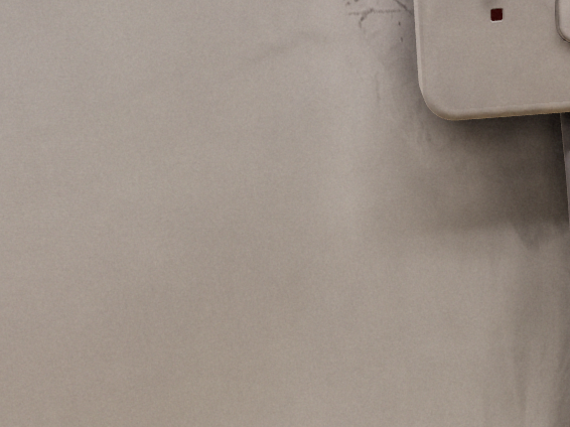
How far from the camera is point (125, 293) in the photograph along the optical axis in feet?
1.24

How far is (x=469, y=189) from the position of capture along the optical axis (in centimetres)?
35.3

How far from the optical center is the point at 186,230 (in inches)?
14.42

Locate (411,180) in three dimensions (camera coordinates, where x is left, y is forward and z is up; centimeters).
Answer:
(-4.1, 35.3, 1.1)

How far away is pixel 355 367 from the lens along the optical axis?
381 mm

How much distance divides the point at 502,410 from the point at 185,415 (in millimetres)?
113

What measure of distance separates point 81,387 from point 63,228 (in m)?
0.06

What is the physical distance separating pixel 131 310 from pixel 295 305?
56mm

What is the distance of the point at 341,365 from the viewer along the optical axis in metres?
0.38

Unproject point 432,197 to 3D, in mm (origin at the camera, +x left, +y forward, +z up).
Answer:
(-48, 355, 5)

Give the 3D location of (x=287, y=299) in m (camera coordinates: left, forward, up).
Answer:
(-0.001, 0.373, -0.029)

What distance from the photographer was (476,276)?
1.196ft

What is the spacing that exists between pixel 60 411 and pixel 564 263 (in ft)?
0.61

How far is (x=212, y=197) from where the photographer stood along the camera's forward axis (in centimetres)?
36.1

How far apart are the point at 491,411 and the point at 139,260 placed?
5.27 inches

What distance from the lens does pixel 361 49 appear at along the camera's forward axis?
0.34m

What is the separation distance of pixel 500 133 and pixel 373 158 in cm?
4.1

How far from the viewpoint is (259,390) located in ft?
1.27
